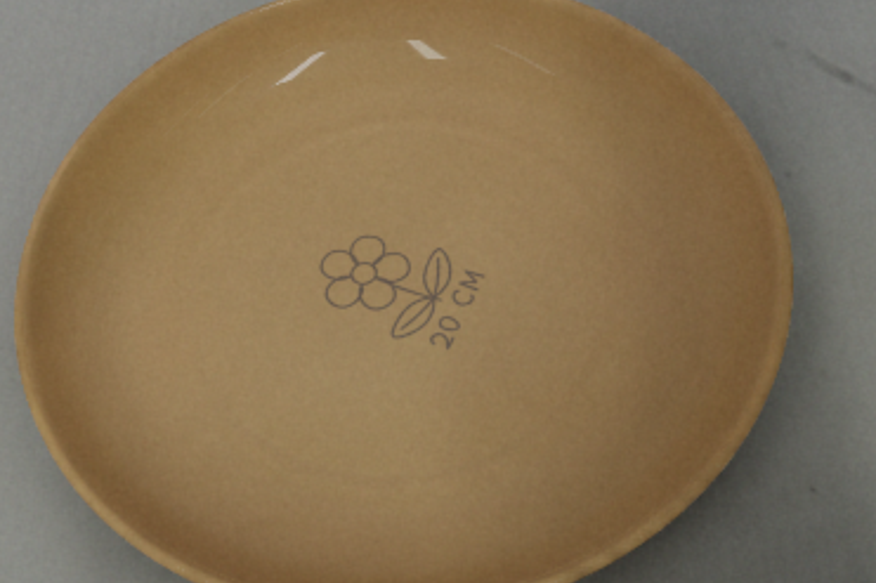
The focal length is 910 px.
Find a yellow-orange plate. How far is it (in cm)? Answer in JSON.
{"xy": [518, 312], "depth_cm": 24.9}
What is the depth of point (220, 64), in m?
0.29
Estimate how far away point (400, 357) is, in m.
0.25
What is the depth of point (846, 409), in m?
0.23
